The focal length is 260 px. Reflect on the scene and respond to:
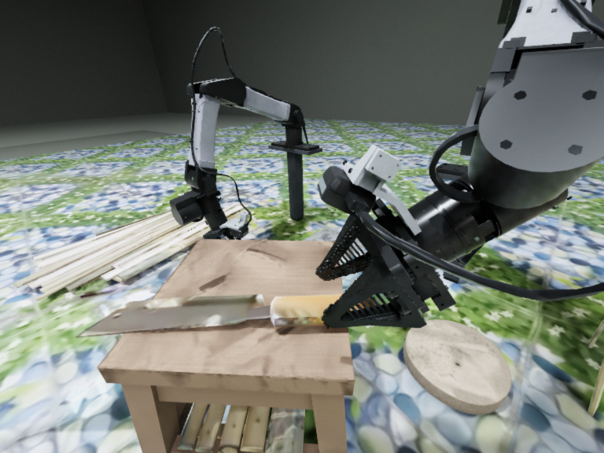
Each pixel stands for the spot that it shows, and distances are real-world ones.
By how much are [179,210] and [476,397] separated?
745 millimetres

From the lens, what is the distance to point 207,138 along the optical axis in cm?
69.0

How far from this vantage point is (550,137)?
0.12 metres

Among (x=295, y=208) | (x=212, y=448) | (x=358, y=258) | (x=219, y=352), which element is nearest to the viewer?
(x=219, y=352)

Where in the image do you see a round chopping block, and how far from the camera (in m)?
[475, 369], 0.479 m

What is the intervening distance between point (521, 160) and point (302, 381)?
23.1 centimetres

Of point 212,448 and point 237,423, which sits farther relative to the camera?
point 237,423

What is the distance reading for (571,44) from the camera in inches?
7.71

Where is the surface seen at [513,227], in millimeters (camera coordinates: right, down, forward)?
(162, 1, 199)

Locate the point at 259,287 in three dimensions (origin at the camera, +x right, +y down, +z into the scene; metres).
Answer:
(-0.056, 0.080, 0.343)

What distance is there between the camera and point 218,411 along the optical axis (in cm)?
35.5

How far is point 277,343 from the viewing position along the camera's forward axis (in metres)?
0.27

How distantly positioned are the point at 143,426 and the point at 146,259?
2.054ft

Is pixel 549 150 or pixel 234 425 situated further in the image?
pixel 234 425

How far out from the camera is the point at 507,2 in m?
0.33

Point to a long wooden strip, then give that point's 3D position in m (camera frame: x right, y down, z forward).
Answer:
(97, 254), at (-0.678, 0.092, 0.862)

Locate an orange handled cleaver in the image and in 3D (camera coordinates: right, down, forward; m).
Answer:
[293,312], at (-0.009, 0.089, 0.268)

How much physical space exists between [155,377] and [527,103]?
0.35 metres

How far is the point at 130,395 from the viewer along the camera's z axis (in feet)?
0.91

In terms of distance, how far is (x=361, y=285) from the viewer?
19.8 cm
